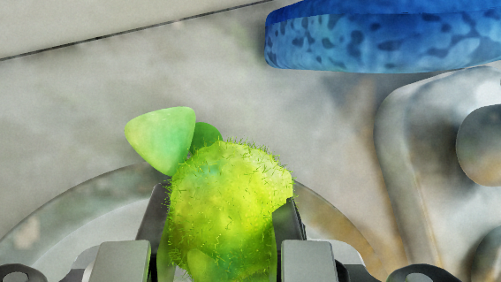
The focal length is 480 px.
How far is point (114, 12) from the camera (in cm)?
13.3
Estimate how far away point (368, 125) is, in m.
0.18
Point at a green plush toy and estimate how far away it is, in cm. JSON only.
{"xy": [237, 198], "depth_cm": 11.1}
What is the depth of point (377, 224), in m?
0.18
